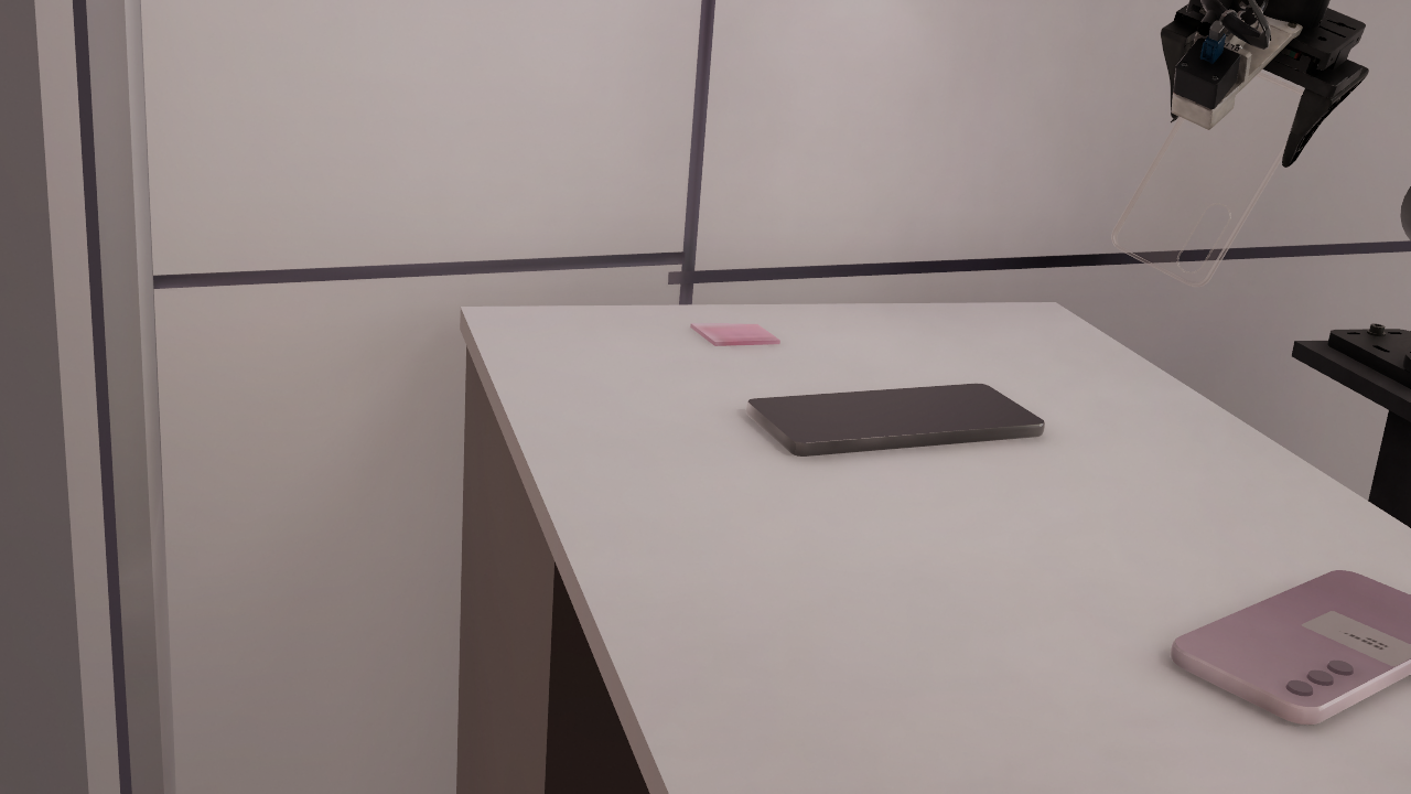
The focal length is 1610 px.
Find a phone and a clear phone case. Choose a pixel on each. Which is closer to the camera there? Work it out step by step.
Phone: at (1304, 629), depth ≈ 72.3 cm
Clear phone case: at (1152, 236), depth ≈ 113.9 cm
Comparison: 72.3 < 113.9
Closer: phone
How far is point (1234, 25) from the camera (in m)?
0.99
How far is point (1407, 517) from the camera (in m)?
1.09
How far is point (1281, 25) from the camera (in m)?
1.04
